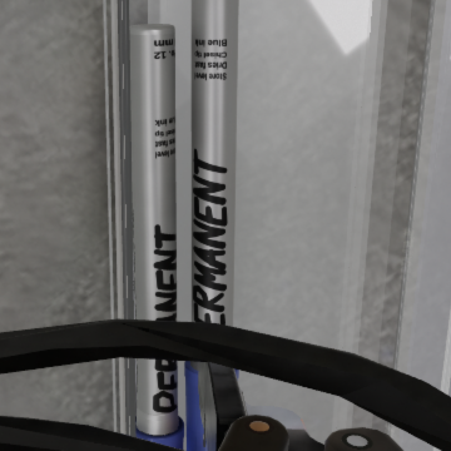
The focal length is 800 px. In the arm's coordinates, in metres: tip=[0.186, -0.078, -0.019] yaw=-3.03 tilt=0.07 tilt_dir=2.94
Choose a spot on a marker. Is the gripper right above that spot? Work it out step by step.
Marker: at (213, 152)
Spot straight below the gripper: (91, 291)
Error right in the picture ≈ 0.034 m
Error up in the picture ≈ 0.053 m
Picture right, in the arm's axes = (cos(yaw), sin(yaw)) = (cos(-3.03), sin(-3.03)) = (-0.994, -0.111)
Picture up, in the arm's axes = (-sin(yaw), cos(yaw)) = (0.111, -0.994)
Move = error right × picture right + error up × picture up = 0.034 × (-0.994, -0.111) + 0.053 × (0.111, -0.994) = (-0.028, -0.056) m
Target = tip + move = (0.186, -0.078) + (-0.028, -0.056) = (0.158, -0.134) m
Length of the move = √((-0.028)² + (-0.056)²) = 0.063 m
Lined up (within 0.02 m)? 0.063 ≥ 0.02, so no
